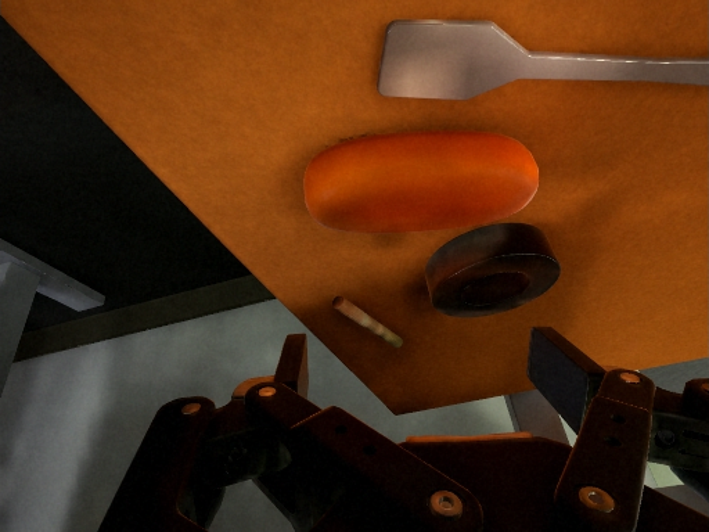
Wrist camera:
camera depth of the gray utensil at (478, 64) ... 5 inches
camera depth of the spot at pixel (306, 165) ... 6 inches
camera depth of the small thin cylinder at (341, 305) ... 9 inches
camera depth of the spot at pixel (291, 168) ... 6 inches
